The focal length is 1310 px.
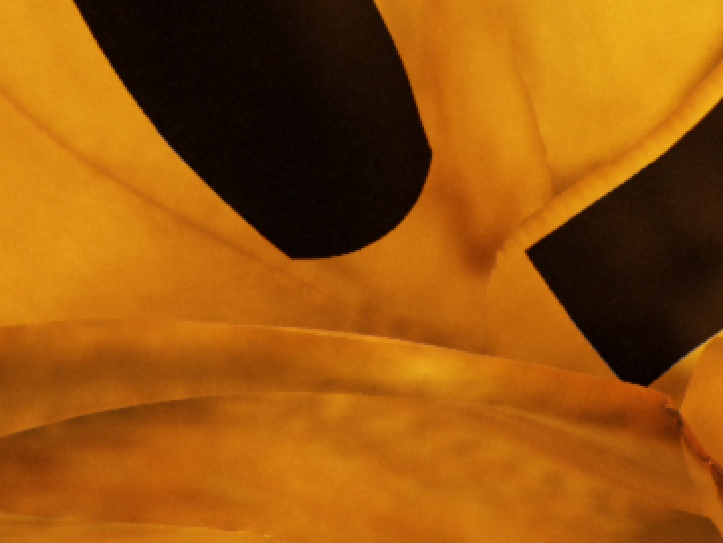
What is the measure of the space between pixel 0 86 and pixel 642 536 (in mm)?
62

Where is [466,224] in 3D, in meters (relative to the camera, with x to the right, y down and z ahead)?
(0.009, -0.004, 0.114)

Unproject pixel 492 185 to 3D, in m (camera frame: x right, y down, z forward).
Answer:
(0.011, -0.008, 0.115)

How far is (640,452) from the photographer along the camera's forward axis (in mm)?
80

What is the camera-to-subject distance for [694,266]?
4.44 inches

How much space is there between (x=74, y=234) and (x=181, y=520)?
3.4 centimetres

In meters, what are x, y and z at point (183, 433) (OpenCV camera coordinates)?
(-0.013, 0.012, 0.094)

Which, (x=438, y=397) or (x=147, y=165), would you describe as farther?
(x=147, y=165)

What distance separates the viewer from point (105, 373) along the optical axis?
0.072 m

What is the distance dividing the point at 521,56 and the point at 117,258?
0.040 m

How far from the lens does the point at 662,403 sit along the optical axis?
0.075 meters

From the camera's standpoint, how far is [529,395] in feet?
0.246

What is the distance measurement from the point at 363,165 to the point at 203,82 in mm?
15

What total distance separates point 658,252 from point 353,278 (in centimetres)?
2.6

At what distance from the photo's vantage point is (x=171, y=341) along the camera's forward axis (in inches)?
2.86

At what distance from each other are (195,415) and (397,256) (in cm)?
2.6

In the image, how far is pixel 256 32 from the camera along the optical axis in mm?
107

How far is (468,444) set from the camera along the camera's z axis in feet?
0.311

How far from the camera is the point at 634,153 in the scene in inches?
4.43
